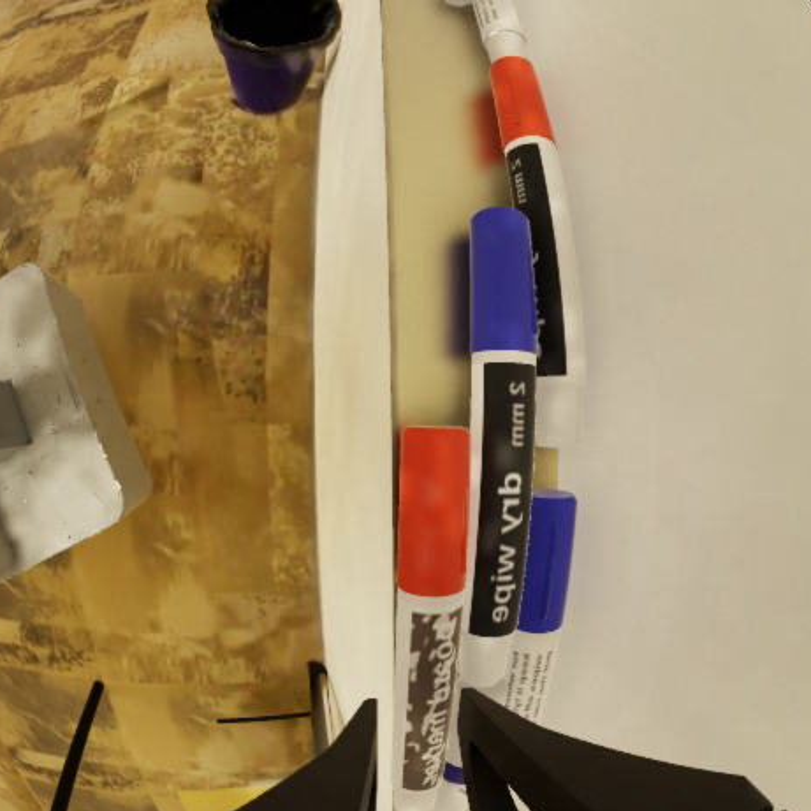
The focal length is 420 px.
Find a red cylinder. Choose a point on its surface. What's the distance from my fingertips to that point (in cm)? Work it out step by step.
Where the fingertips would meet: pixel (417, 712), depth ~ 8.8 cm
Red cylinder: pixel (444, 546), depth ~ 9.4 cm
Ahead = object depth - fingertip depth = 9.4 - 8.8 = 0.6 cm
Right of the fingertips ~ 0.5 cm
Down from the fingertips ~ -4.5 cm
Total distance = sqrt(ahead**2 + right**2 + down**2) = sqrt(0.6**2 + 0.5**2 + (-4.5)**2) = 4.6 cm
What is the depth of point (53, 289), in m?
0.560
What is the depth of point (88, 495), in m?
0.564
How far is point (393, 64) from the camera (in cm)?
10.8
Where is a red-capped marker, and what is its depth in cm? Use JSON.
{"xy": [423, 725], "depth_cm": 9.5}
